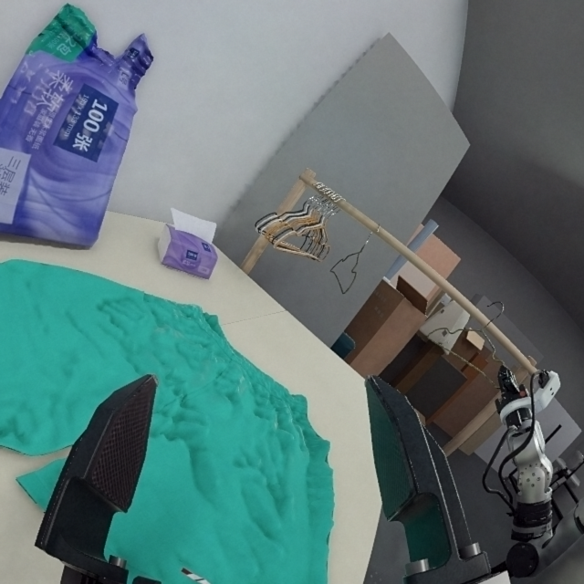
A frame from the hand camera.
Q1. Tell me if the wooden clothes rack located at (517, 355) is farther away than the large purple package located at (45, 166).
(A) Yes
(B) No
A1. (A)

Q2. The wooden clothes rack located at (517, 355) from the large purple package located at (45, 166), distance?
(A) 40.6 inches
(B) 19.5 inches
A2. (A)

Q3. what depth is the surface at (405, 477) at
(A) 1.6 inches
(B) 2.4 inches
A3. (B)

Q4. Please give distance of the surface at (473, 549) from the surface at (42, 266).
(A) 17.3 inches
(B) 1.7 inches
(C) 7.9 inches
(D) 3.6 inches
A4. (A)

